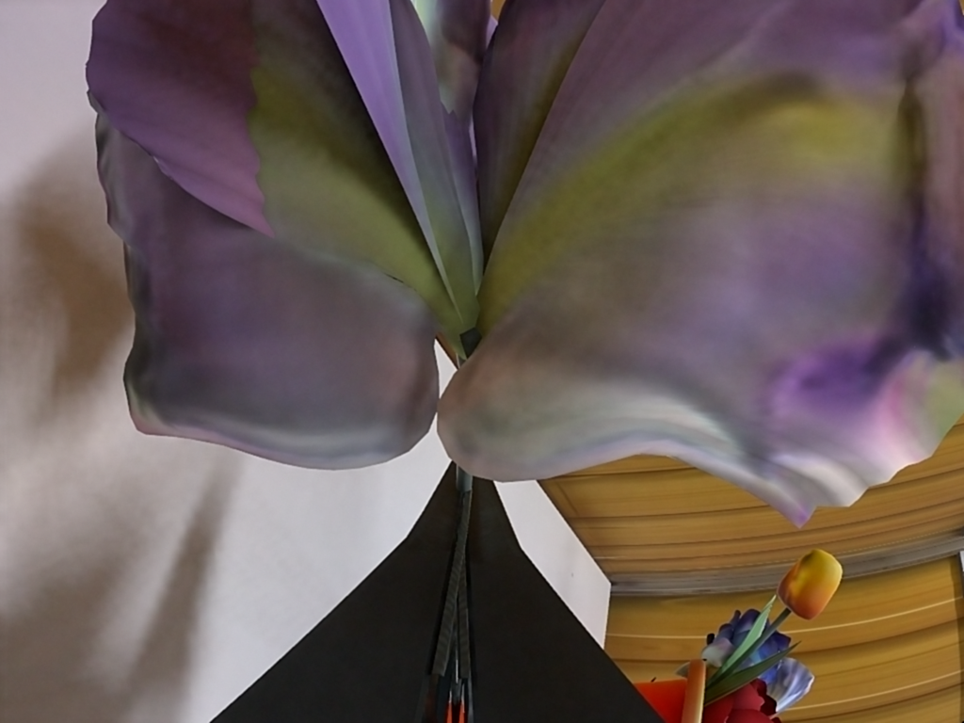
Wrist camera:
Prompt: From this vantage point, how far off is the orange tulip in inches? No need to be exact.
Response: 7 inches

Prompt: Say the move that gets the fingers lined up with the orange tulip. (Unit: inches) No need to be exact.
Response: 7 inches right; 5 inches down

